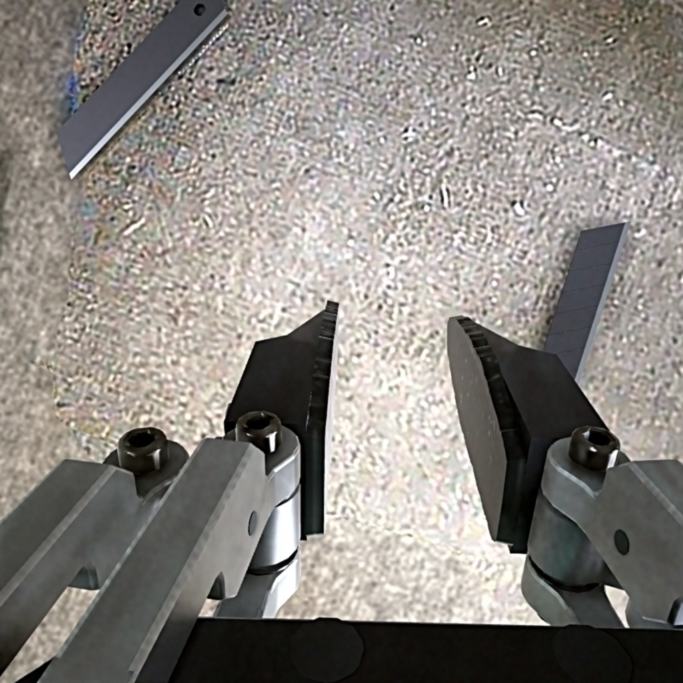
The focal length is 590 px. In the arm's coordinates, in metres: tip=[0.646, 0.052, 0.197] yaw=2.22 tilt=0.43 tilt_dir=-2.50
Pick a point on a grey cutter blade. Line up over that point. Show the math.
Grey cutter blade: pixel (575, 345)
Where the gripper would land: (374, 333)
Offset right in the picture ≈ 0.082 m
Offset up in the picture ≈ -0.002 m
Picture right, in the arm's axes = (cos(yaw), sin(yaw)) = (cos(2.22), sin(2.22)) = (-0.605, 0.797)
Picture up, in the arm's axes = (-sin(yaw), cos(yaw)) = (-0.797, -0.605)
Move = offset right × picture right + offset up × picture up = 0.082 × (-0.605, 0.797) + (-0.002) × (-0.797, -0.605) = (-0.048, 0.067) m
New position = tip + move = (0.646, 0.052) + (-0.048, 0.067) = (0.598, 0.119) m
Distance to move = √((-0.048)² + 0.067²) = 0.082 m
Lined up already (within 0.02 m)? 0.082 ≥ 0.02, so no
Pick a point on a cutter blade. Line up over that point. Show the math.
Cutter blade: pixel (76, 144)
Where the gripper would land: (374, 333)
Offset right in the picture ≈ -0.127 m
Offset up in the picture ≈ 0.075 m
Picture right, in the arm's axes = (cos(yaw), sin(yaw)) = (cos(2.22), sin(2.22)) = (-0.605, 0.797)
Picture up, in the arm's axes = (-sin(yaw), cos(yaw)) = (-0.797, -0.605)
Move = offset right × picture right + offset up × picture up = -0.127 × (-0.605, 0.797) + 0.075 × (-0.797, -0.605) = (0.017, -0.147) m
New position = tip + move = (0.646, 0.052) + (0.017, -0.147) = (0.663, -0.095) m
Distance to move = √(0.017² + (-0.147)²) = 0.148 m
Lined up already (within 0.02 m)? 0.148 ≥ 0.02, so no
